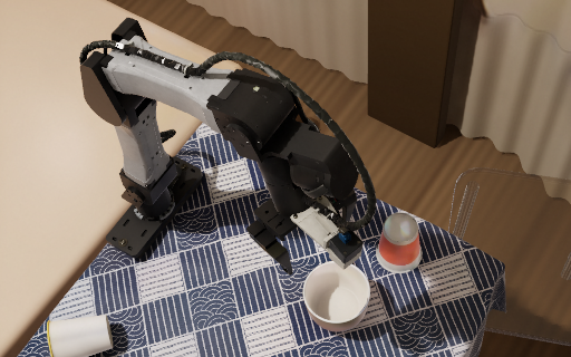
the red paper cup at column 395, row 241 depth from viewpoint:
126 centimetres.
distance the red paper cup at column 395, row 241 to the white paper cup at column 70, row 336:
53 centimetres.
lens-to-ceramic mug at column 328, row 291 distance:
132 centimetres.
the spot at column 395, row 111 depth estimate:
231 centimetres.
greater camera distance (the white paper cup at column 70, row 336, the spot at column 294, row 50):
The spot at column 294, row 50.
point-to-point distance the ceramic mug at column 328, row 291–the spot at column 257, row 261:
13 centimetres.
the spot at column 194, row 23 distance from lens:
268 centimetres.
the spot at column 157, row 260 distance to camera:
138 centimetres.
